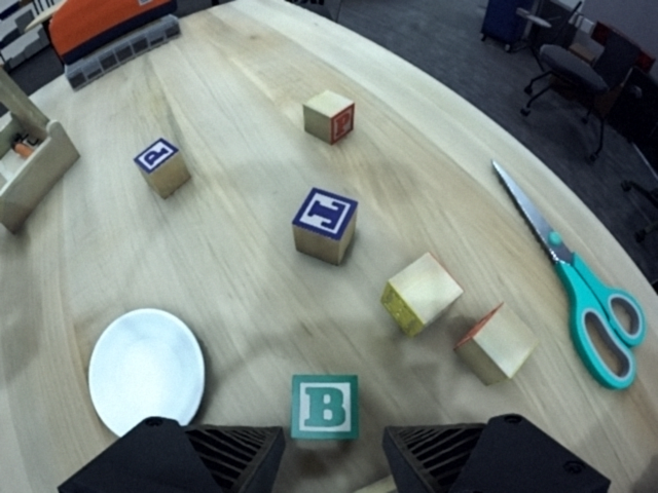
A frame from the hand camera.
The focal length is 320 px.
The off-center distance of the teal scissors at (589, 298) from the gripper centerline is 178 mm to the right.
Centering the tool tip on the small plate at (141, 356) calls for a sideways translation of 113 mm to the left.
For a straight-on approach to point (580, 335), shift the end effector 160 mm to the right and 26 mm up.
Aiming the tool tip at point (280, 129) without moving forward requires 44 mm to the left and 191 mm up.
For the fingertips to be even with point (580, 335), the arm must advance 24 mm.
The off-center distance of point (188, 361) from the gripper centerline is 79 mm to the left.
The forward offset of the teal scissors at (589, 298) from the gripper's fingertips along the gripper's axis is 35 mm.
